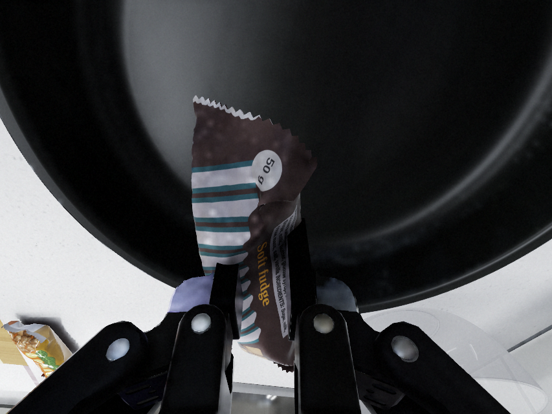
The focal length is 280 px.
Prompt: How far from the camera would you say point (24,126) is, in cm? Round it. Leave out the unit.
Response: 12

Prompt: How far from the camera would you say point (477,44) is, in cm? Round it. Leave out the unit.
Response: 15

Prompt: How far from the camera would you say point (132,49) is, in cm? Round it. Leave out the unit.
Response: 15

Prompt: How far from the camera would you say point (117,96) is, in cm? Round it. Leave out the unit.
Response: 16

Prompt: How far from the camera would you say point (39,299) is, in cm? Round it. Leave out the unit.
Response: 30

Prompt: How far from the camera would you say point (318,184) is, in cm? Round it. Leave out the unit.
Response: 20

